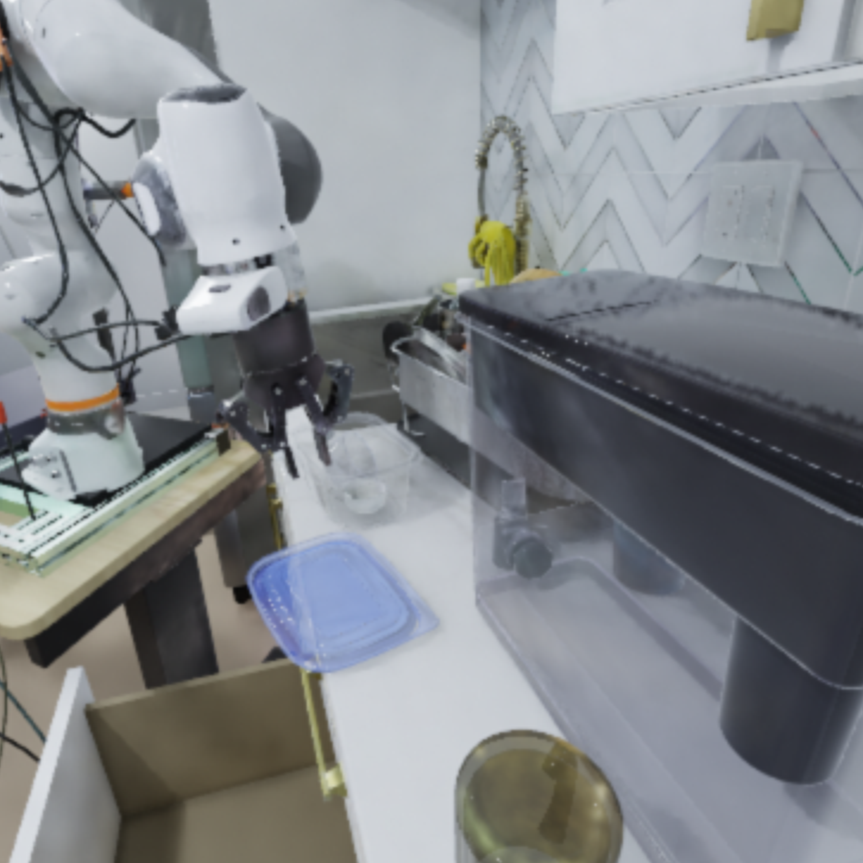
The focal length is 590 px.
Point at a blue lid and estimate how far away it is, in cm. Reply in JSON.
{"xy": [350, 621], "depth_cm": 46.4}
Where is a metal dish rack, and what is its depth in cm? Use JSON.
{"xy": [450, 410], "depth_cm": 62.7}
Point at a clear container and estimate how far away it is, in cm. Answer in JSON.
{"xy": [780, 659], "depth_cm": 19.7}
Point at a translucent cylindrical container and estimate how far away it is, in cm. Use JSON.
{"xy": [543, 804], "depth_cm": 24.7}
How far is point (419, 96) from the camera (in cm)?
140.7
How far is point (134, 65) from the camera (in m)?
0.60
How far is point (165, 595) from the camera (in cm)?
108.0
